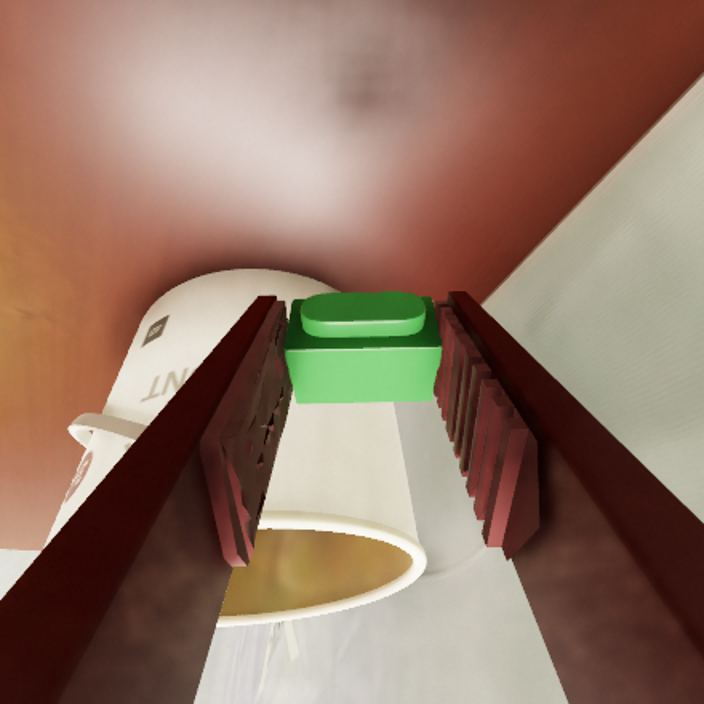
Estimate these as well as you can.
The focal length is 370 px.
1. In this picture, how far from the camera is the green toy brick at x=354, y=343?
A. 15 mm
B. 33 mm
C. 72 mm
C. 72 mm
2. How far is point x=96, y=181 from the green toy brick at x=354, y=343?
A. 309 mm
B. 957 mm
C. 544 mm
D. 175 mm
D. 175 mm
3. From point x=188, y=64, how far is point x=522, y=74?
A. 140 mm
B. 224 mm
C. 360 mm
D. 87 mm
A. 140 mm
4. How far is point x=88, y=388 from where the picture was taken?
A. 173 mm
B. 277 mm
B. 277 mm
